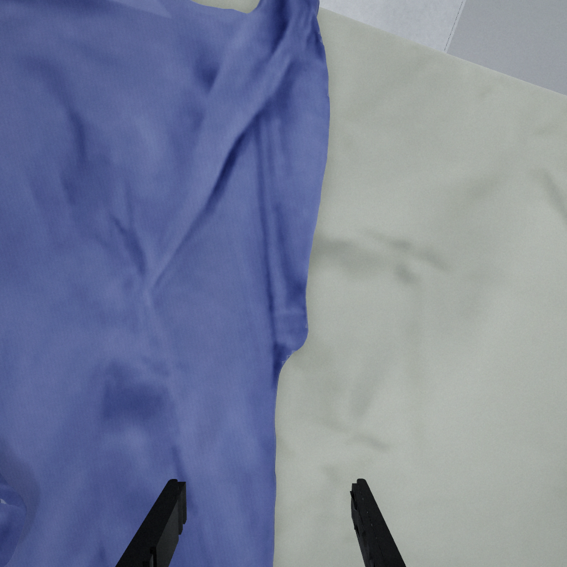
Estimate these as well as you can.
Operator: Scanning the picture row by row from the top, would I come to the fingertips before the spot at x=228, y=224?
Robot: no
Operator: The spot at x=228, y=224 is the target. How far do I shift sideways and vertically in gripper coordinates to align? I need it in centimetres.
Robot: left: 1.8 centimetres, up: 11.4 centimetres
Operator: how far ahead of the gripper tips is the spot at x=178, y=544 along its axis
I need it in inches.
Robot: approximately 0.9 inches
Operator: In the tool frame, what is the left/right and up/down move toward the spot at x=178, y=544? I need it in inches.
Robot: left: 1.8 inches, down: 1.8 inches
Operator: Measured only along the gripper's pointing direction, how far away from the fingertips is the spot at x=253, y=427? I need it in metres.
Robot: approximately 0.022 metres
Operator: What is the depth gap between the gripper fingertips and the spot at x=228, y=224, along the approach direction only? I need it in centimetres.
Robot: approximately 2.0 centimetres
